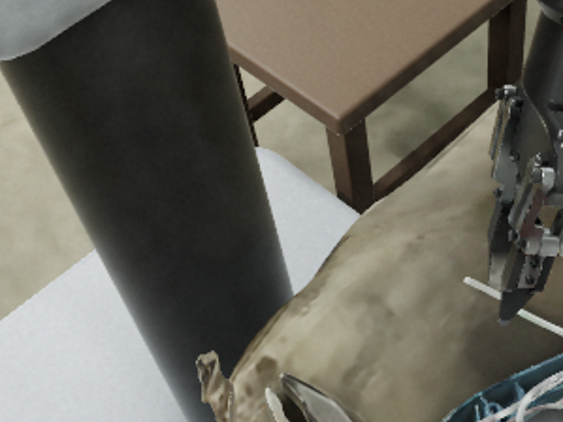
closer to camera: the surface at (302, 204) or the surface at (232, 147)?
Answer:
The surface at (232, 147)
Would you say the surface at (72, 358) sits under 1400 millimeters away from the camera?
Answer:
Yep
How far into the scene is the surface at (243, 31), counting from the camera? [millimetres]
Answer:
Roughly 1125 millimeters
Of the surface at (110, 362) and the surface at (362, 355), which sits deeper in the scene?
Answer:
The surface at (110, 362)
